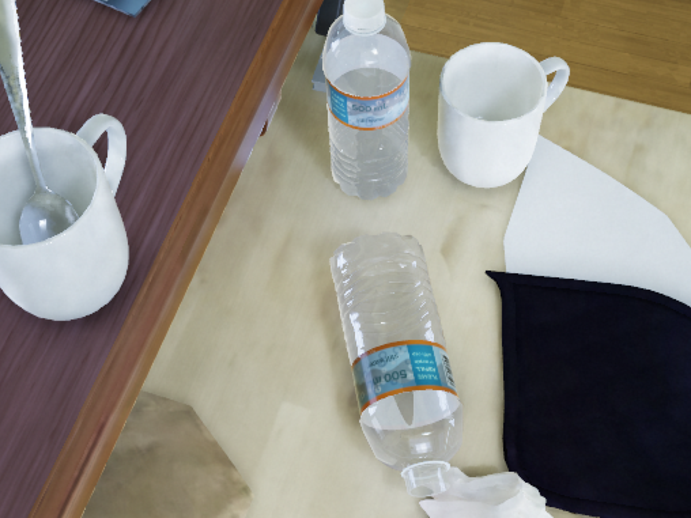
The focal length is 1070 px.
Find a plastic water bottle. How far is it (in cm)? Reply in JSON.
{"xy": [377, 72], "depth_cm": 74.8}
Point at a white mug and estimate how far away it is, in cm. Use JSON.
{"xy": [483, 142], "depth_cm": 81.5}
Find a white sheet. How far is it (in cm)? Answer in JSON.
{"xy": [584, 223], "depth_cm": 86.1}
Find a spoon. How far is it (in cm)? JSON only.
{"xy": [2, 16], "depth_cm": 56.7}
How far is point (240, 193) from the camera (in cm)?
89.1
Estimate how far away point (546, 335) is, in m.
0.802
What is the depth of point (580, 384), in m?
0.783
